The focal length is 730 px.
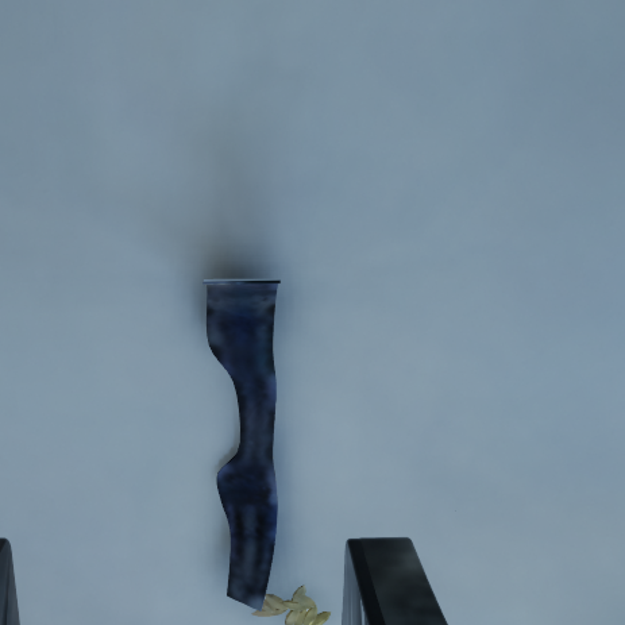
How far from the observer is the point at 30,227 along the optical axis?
0.422ft

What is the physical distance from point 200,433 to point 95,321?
0.112 feet

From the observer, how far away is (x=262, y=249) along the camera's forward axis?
13.3 centimetres

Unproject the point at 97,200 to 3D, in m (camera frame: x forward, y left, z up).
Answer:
(0.127, 0.038, 0.020)

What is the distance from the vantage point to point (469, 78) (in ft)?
0.397

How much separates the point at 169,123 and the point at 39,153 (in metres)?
0.023

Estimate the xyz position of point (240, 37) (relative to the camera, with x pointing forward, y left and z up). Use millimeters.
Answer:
(116, 11, 42)

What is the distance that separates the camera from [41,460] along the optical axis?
15.6cm

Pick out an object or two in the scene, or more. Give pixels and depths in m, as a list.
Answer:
- dark wavy strip (242, 493): 0.160 m

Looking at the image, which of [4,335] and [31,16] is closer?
[31,16]

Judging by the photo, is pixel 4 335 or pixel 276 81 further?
pixel 4 335

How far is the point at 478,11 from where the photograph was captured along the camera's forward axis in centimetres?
11.6

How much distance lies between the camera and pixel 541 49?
0.393 feet

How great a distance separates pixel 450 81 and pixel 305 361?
0.057m

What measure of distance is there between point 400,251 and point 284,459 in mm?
54

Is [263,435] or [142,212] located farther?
[263,435]

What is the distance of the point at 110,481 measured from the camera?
0.160 metres

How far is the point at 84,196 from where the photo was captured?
0.126 m
